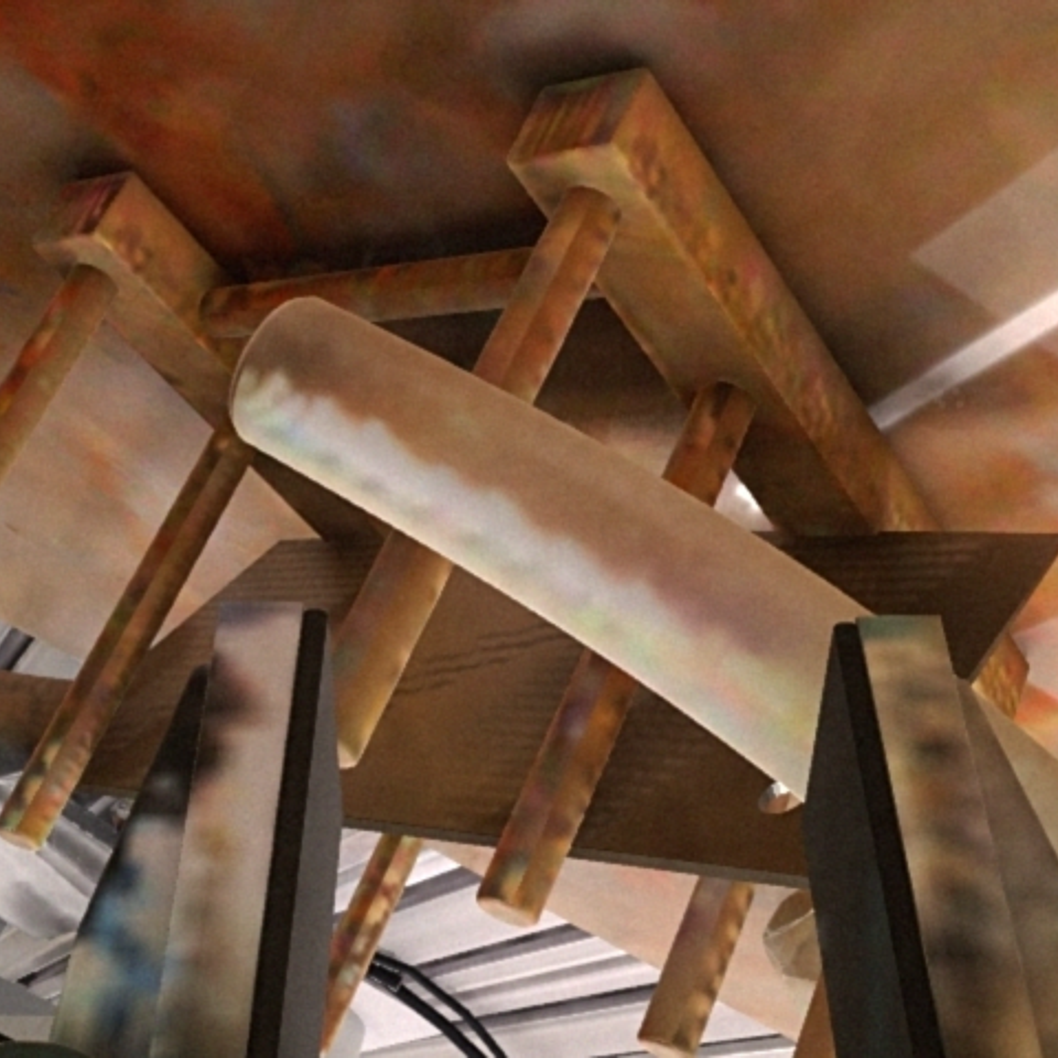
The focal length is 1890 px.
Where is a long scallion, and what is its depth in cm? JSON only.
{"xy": [470, 477], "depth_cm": 18.1}
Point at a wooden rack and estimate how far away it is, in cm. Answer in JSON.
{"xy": [591, 175], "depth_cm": 26.2}
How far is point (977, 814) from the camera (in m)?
0.103
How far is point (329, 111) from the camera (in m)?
0.301
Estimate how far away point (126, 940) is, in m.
0.097
